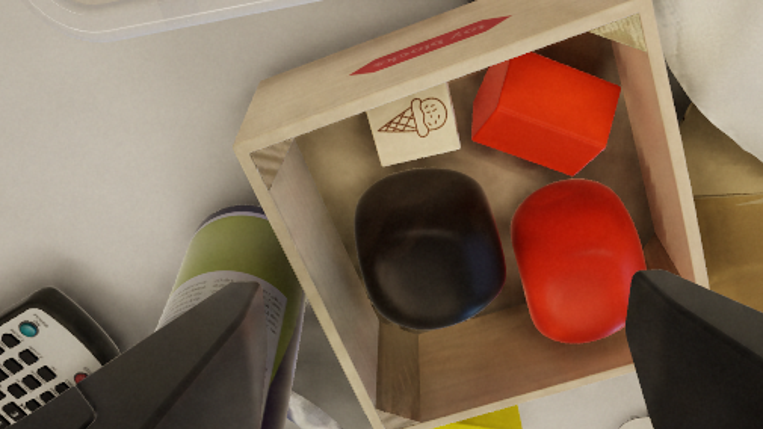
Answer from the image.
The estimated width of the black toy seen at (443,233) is 51 millimetres.
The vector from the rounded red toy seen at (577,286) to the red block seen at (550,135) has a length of 54 millimetres.
